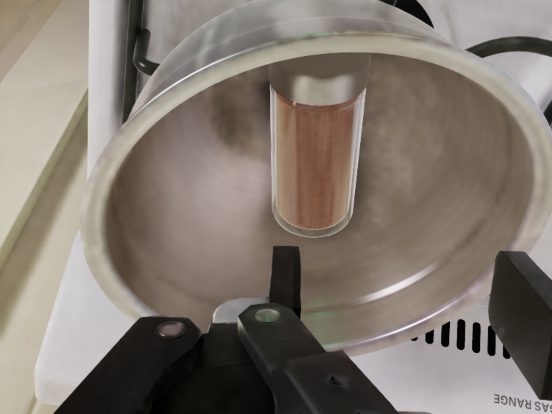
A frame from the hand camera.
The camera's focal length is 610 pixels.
Range to point [300, 55]?
[A] 9.8 cm
[B] 17.4 cm
Answer: B
Please report the distance between the lens and point [392, 400].
[A] 38.1 cm
[B] 66.3 cm
[C] 200.5 cm
[D] 115.3 cm
Answer: A
is point [100, 324] nearer to camera compared to the stove grate near [139, 39]
[A] No
[B] Yes
Answer: A
